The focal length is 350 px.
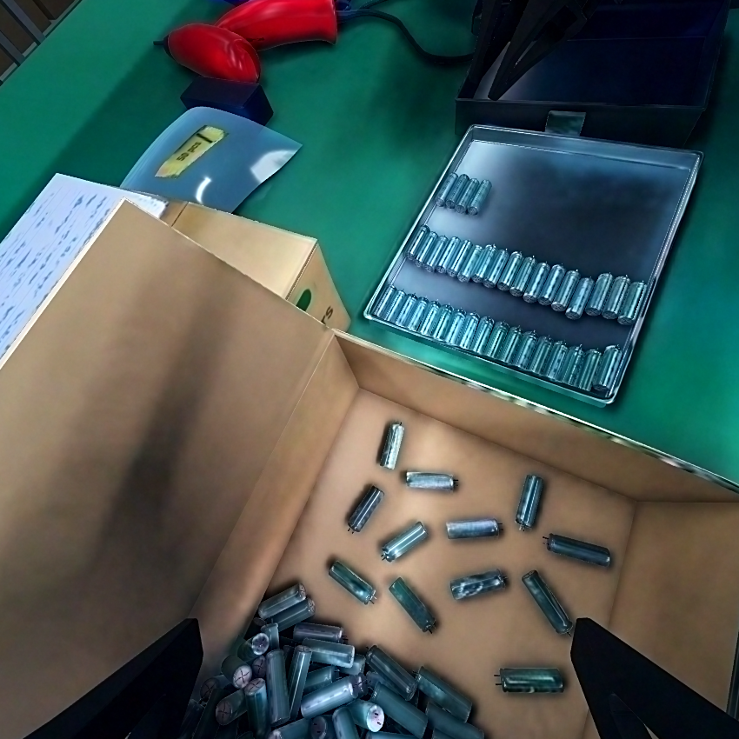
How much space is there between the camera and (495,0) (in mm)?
289

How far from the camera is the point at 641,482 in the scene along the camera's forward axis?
0.708ft

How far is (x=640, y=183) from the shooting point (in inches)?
14.86

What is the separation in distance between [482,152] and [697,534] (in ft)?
1.472

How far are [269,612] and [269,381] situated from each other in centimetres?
21.3

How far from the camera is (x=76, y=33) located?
2.986 ft

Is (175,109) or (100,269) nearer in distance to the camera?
(100,269)

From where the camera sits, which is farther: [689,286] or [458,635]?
[689,286]

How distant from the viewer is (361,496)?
313mm

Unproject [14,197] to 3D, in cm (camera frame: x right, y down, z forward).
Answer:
(-66.3, -31.5, 68.3)

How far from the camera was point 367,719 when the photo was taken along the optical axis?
0.700 feet

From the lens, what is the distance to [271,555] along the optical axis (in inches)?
11.17

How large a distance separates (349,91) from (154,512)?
0.638 metres

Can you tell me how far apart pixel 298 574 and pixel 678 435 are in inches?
13.61

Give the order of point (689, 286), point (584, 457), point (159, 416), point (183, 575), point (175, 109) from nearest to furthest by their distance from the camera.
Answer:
1. point (159, 416)
2. point (183, 575)
3. point (584, 457)
4. point (689, 286)
5. point (175, 109)

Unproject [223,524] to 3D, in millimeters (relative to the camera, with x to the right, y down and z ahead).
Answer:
(-87, 94, 201)

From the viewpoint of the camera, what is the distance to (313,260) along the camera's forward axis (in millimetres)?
289
